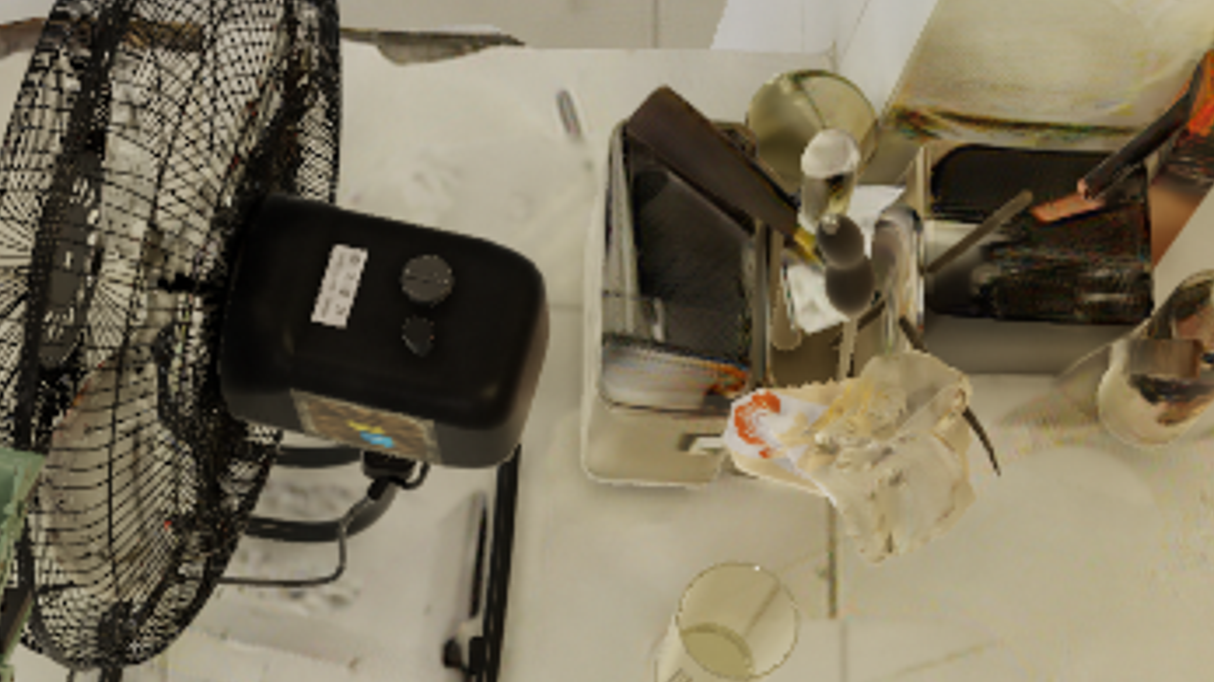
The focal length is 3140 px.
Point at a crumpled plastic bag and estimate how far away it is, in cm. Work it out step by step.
Position in the image: (911, 410)
Edge pixels: (839, 384), (887, 559)
Apparent span = sqrt((887 - 839)^2 + (559 - 384)^2) = 181 px
Real span ≈ 9.7 cm
Distance from the camera = focal length * real span / apparent span = 3140 * 9.7 / 181 = 168.3 cm
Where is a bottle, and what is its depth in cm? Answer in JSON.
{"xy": [1177, 403], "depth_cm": 183.3}
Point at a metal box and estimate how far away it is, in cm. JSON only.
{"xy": [683, 365], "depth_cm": 172.4}
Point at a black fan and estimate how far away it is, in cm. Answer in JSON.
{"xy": [460, 365], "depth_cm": 154.0}
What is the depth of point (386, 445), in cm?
160.2
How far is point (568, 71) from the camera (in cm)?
196.2
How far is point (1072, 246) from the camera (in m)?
1.79
